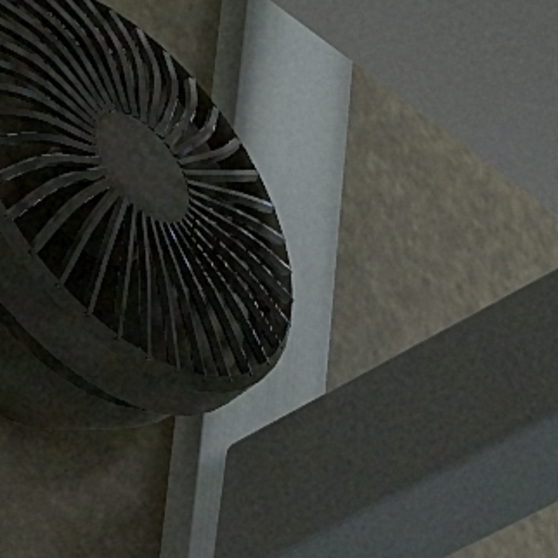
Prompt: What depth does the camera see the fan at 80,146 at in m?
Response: The camera is 1.73 m from the fan at 80,146.

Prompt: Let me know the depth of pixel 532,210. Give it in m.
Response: Roughly 2.13 m from the viewpoint.

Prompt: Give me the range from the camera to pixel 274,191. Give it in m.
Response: The camera is 1.91 m from pixel 274,191.

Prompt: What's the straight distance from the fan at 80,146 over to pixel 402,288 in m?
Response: It comes to 0.33 m.

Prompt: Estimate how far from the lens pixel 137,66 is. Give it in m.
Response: Roughly 1.80 m.

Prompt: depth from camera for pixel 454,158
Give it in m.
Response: Around 2.09 m.

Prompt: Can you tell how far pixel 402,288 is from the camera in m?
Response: Depth: 2.01 m.

